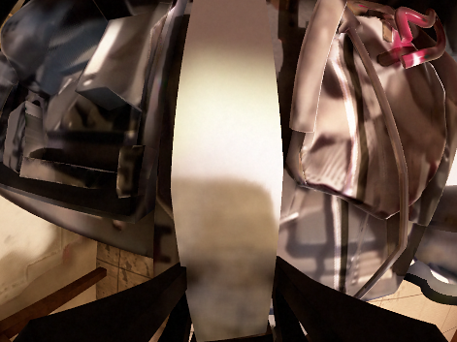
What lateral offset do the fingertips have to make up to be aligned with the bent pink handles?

0.10 metres right, roughly.

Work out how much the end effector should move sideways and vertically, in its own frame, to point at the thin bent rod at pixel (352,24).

Move 0.07 metres right and 0.13 metres up.

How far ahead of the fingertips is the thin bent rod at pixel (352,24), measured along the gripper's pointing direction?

About 0.04 metres.

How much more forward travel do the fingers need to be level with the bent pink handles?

Something like 0.03 metres.

